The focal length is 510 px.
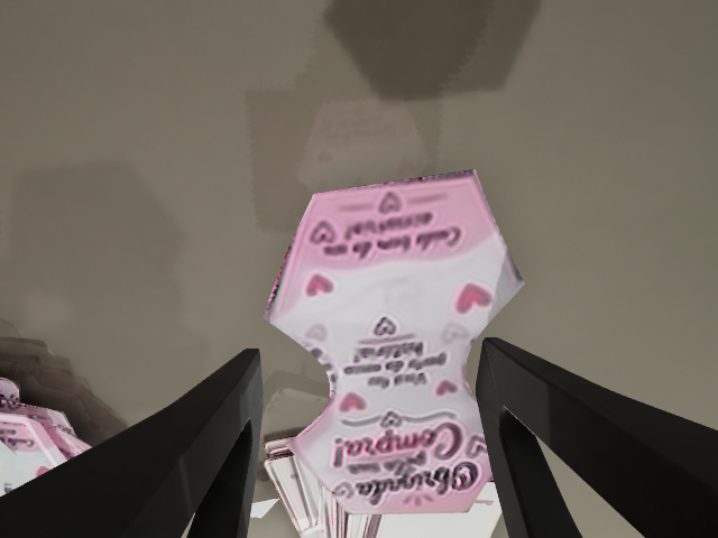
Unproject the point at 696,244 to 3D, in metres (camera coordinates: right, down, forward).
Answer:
(0.097, -0.007, 0.151)

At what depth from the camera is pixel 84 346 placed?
0.156 meters

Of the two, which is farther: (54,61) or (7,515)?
(54,61)

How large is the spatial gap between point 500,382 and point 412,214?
0.034 meters

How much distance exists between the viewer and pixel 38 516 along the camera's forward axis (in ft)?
0.139

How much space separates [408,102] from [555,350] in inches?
3.64

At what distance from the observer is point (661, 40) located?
0.412 ft

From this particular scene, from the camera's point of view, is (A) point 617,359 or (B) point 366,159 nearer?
(B) point 366,159

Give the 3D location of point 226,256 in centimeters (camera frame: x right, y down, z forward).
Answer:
(-3.9, -0.4, 14.5)

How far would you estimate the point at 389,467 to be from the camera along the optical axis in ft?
0.384

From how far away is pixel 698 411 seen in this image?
0.591 feet

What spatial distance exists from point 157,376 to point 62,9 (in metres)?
0.107

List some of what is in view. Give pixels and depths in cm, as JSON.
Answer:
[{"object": "pink tag", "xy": [397, 277], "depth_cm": 9.5}]

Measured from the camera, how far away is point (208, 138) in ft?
0.425

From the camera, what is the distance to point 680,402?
178mm

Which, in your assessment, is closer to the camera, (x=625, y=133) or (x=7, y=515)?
(x=7, y=515)

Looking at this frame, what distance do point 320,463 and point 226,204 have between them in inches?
2.83

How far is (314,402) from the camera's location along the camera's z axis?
170 millimetres
